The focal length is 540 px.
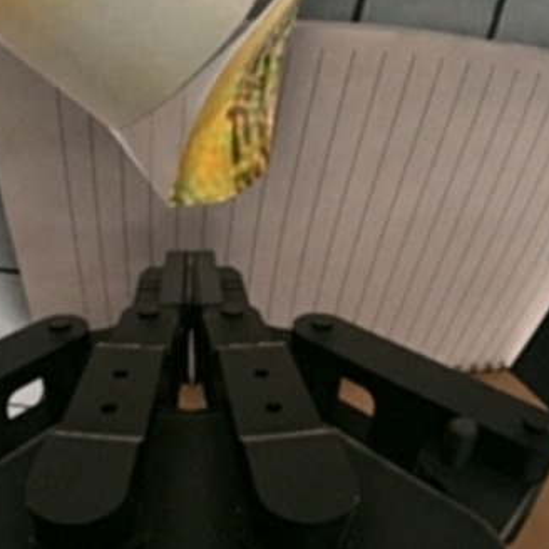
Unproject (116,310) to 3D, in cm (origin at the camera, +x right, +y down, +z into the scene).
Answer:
(-5.5, 1.3, 18.0)

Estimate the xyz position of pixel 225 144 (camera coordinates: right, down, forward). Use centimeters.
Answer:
(-1.0, -2.8, 11.2)

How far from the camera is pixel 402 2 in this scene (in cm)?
12.1

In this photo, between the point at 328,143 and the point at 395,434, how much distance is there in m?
0.08

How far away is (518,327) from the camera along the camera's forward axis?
219 millimetres

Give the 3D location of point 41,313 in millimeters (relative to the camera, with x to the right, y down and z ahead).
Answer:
(-82, 15, 177)

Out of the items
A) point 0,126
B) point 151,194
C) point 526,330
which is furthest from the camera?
point 526,330

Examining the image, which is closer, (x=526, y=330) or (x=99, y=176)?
(x=99, y=176)

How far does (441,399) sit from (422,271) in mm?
103

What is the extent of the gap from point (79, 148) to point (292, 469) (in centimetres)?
10.7

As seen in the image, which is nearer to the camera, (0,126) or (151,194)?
(0,126)

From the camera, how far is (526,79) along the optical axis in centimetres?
13.5

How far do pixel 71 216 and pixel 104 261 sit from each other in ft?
0.07

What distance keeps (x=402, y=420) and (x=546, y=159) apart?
0.11 metres

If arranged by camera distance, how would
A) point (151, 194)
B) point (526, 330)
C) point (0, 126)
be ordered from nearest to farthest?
point (0, 126)
point (151, 194)
point (526, 330)

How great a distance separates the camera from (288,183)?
5.95 inches

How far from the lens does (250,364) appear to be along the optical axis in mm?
86

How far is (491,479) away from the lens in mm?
79

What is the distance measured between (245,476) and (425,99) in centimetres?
11.1

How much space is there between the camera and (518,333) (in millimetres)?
223

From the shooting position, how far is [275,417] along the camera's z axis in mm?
74

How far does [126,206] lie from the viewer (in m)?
0.15
